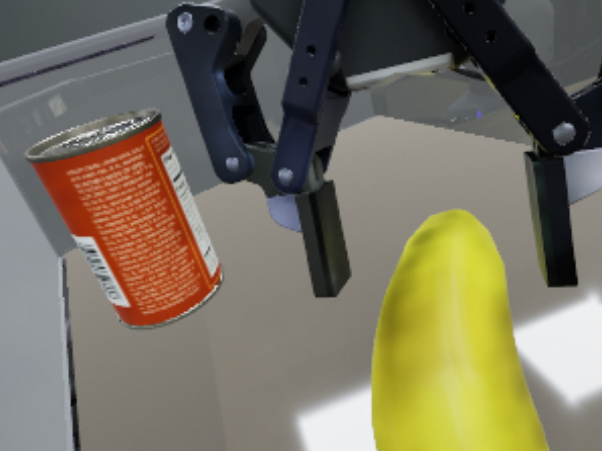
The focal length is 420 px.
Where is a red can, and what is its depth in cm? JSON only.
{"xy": [144, 274], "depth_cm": 17.6}
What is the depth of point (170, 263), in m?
0.180
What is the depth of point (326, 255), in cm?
14.0
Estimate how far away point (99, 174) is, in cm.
15.7
